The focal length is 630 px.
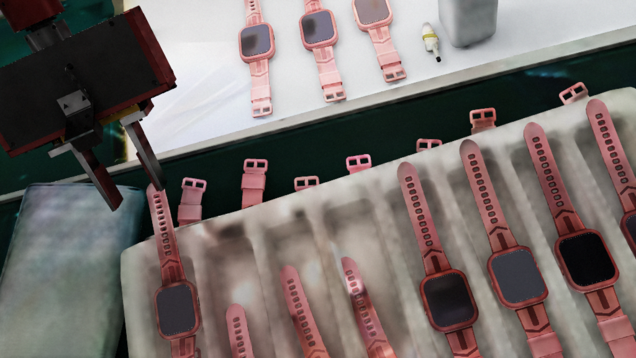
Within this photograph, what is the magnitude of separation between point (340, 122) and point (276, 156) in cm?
8.1

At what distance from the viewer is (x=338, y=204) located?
60.6 centimetres

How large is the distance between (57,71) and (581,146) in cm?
48.4

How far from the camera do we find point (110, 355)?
0.639 m

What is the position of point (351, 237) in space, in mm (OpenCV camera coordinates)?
(32, 57, 614)

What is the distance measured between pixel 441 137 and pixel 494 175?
0.087 meters

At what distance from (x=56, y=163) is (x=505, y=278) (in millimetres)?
546

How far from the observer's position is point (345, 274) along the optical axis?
594 millimetres

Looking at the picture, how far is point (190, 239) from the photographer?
0.623 metres

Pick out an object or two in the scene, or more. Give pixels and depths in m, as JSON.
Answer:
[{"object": "grey strip", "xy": [535, 61], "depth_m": 0.678}, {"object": "pink watch", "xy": [185, 211], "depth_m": 0.665}]

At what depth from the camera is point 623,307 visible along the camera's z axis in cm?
53.6

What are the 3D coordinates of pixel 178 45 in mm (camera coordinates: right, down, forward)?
(-180, -172, 812)

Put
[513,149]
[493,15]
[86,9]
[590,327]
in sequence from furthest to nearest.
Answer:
[86,9] > [493,15] > [513,149] > [590,327]

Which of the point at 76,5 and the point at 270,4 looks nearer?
the point at 270,4

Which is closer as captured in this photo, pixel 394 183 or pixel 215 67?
pixel 394 183

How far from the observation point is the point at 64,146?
0.567m

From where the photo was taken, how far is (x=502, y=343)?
0.522 m

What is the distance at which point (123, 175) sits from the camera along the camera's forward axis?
73.6 cm
